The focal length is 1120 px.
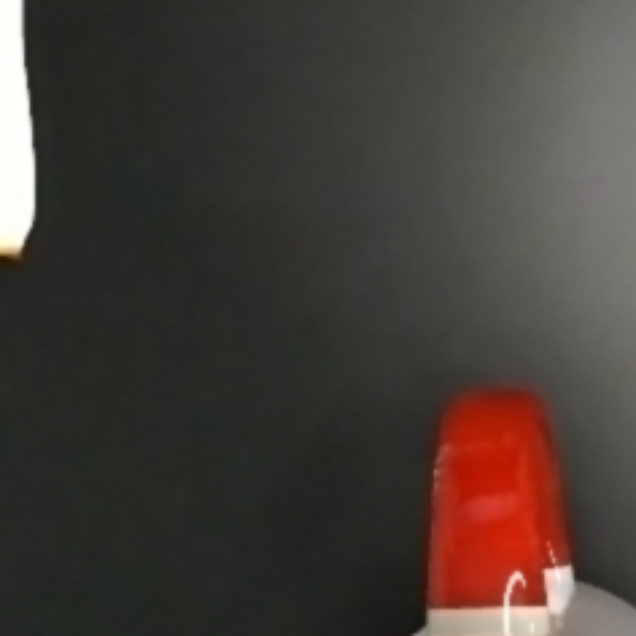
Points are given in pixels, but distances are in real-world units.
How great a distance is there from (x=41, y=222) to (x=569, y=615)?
0.17 metres

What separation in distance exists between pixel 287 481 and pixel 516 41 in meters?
0.12

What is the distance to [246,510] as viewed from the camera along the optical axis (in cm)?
28.3

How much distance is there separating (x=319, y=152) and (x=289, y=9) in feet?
0.12

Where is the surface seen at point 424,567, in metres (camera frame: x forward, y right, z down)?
(0.270, 0.026, 0.061)

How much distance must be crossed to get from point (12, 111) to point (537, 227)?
0.458 ft

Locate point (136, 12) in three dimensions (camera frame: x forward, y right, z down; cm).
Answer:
(29.8, -4.6, -7.8)

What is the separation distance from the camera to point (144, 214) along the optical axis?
0.965 ft

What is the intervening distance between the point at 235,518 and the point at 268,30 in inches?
4.84

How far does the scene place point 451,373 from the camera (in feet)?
0.89

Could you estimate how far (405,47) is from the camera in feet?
0.91

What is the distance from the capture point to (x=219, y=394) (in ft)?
0.94

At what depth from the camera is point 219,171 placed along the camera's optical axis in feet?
0.95

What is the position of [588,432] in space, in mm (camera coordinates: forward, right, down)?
(261, 64, 27)

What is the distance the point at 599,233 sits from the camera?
263mm

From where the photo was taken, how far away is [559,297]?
265 millimetres

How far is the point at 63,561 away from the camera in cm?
29.5

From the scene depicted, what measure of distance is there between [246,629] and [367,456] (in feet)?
0.18
